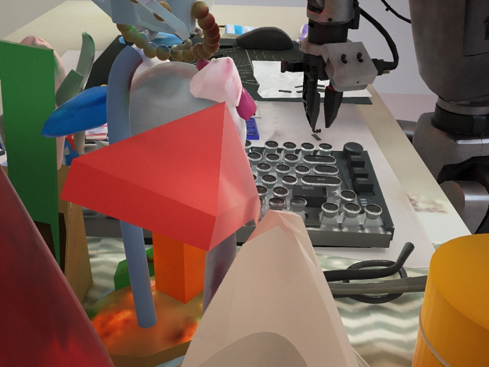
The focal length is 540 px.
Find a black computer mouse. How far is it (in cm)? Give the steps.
Position in the image: (254, 35)
Endpoints: (237, 37), (289, 37)
Span in pixels = 289 − 237 = 52 px
Real span ≈ 11.0 cm
Depth = focal length × real span ÷ span in pixels = 540 × 11.0 ÷ 52 = 114.2 cm
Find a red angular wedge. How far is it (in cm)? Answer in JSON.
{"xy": [159, 192], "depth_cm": 19.6}
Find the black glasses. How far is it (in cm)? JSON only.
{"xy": [393, 288], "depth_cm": 42.2}
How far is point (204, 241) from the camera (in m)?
0.203
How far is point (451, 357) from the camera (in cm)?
28.7
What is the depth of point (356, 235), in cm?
49.2
